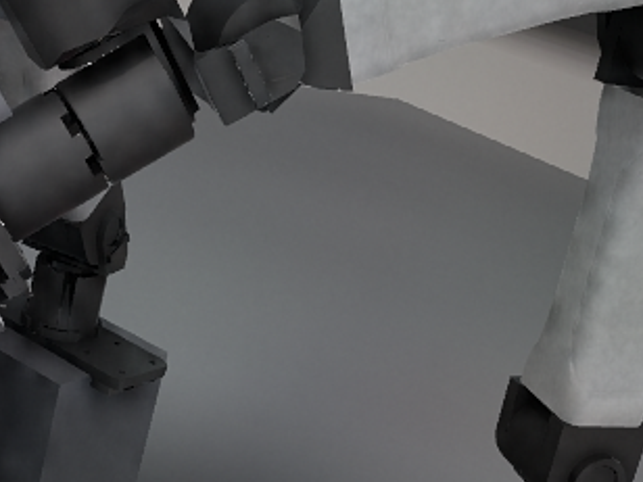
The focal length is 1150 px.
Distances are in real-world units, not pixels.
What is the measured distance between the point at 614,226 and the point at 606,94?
7.7 centimetres

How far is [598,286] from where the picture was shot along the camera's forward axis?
2.235 feet

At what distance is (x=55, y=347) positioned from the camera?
93.3 centimetres

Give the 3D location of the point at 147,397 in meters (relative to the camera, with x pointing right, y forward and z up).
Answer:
(-0.155, 1.004, -0.139)

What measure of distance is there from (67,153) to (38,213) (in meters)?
0.03

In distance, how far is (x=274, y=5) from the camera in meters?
0.54

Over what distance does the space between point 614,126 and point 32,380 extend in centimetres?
49.1

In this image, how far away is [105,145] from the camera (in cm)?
53.8

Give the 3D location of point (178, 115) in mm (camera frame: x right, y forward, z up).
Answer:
(-69, 549, 60)

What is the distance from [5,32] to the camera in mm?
743

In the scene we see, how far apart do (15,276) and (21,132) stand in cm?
6.8

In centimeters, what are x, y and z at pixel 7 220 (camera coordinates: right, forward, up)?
(-14.8, 53.1, 1.0)

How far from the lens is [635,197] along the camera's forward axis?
0.66 m

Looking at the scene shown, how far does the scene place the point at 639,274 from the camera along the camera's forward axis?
682mm

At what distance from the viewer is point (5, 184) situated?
0.53m

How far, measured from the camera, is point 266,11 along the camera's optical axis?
0.54 m

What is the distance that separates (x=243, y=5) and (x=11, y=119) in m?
0.12

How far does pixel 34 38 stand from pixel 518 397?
390 mm
